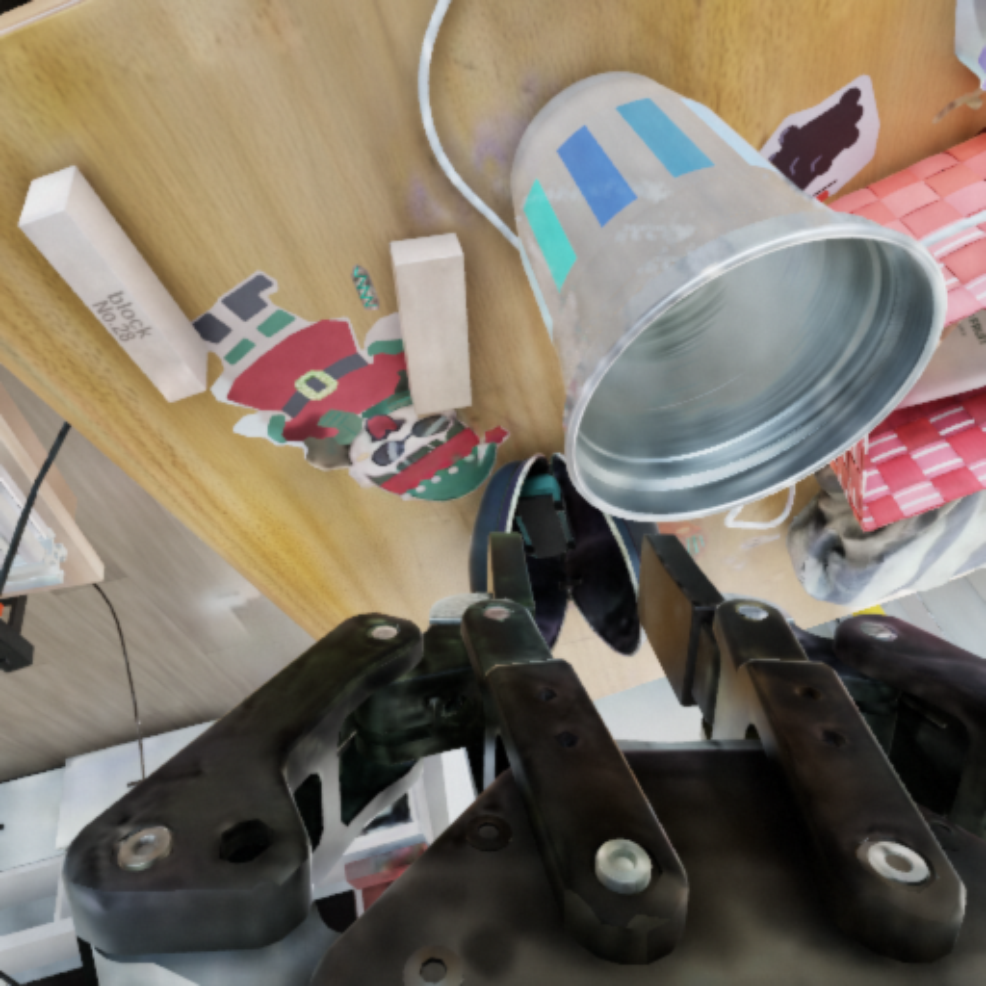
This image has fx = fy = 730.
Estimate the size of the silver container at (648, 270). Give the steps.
Physical size ≈ 12.1 cm
Edges: (516, 221), (860, 440)
Size in pixels = √((860 - 516)² + (440 - 221)²) = 408 px
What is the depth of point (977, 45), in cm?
25.2
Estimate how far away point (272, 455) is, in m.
0.332
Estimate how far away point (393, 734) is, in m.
0.118
